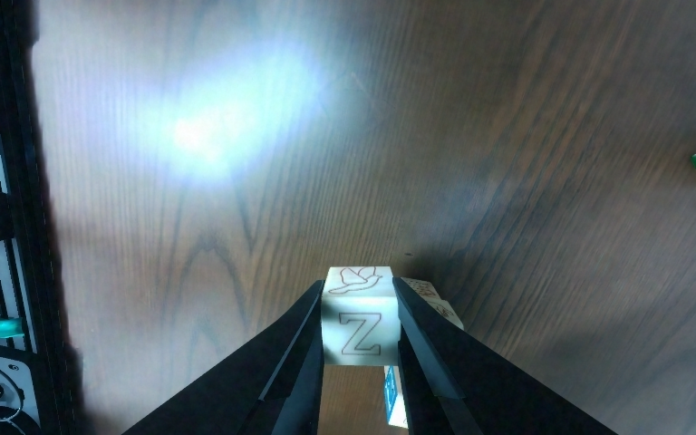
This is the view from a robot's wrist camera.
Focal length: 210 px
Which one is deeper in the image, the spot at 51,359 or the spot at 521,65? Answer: spot at 51,359
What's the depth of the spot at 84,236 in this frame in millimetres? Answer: 206
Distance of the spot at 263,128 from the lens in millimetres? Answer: 173
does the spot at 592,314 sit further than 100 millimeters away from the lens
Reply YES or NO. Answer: YES.
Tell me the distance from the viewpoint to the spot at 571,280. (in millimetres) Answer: 185
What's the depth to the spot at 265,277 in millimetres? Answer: 204
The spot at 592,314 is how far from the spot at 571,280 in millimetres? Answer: 42
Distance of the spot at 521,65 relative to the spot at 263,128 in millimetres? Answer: 202
